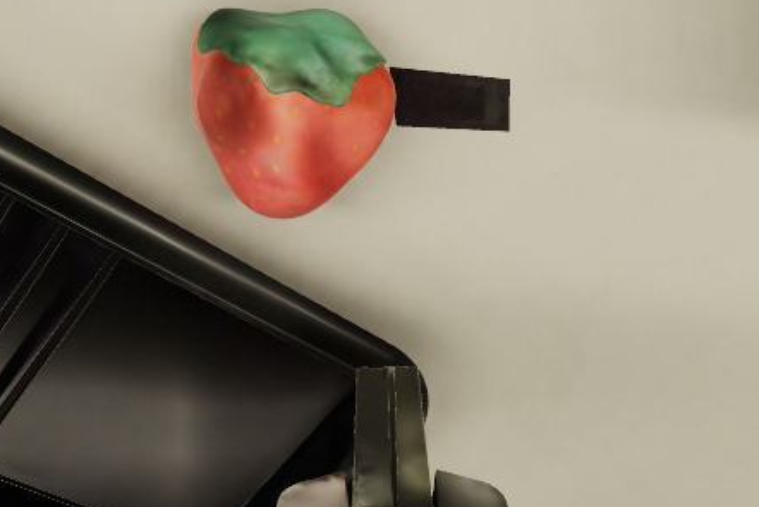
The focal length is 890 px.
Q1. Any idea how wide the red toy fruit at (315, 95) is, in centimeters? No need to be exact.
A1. 5 centimeters.

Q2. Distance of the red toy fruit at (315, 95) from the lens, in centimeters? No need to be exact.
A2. 22 centimeters.

